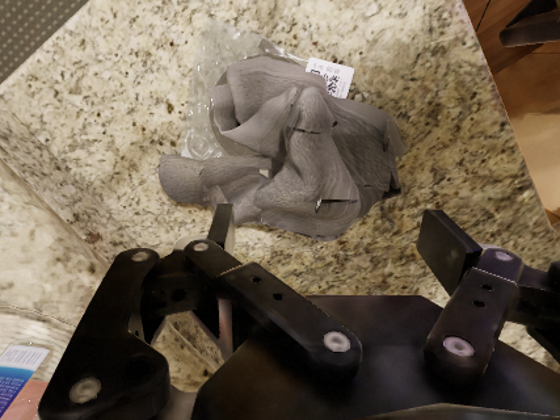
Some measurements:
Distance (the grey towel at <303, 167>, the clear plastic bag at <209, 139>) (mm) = 137
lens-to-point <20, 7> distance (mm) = 1068
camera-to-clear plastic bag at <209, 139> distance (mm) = 396
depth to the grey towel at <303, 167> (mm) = 317
